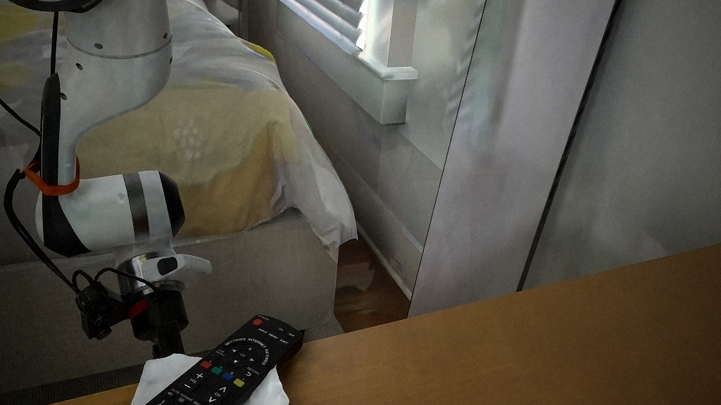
Which sits closer to the camera, point x=24, y=205 or the black remote near x=265, y=339, in this frame?
(1) the black remote near x=265, y=339
(2) point x=24, y=205
Answer: (1) the black remote near x=265, y=339
Find out if point x=159, y=202 is farther than 4 ft from the camera
(1) Yes
(2) No
Answer: (2) No
From this vantage point, how far off is point x=503, y=114? A rough figure will do.
Answer: 4 ft
please estimate depth for point x=10, y=320
(1) 15 ft
(2) 8 ft
(3) 4 ft
(4) 2 ft
Answer: (3) 4 ft
